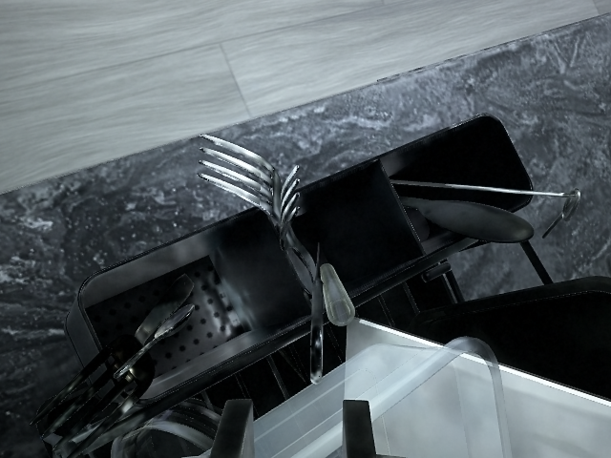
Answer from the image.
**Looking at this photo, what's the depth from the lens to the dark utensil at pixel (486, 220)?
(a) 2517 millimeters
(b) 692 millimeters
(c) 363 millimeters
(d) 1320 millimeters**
c

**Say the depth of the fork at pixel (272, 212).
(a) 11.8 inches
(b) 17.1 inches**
a

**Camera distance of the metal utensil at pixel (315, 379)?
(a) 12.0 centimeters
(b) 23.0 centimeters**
b

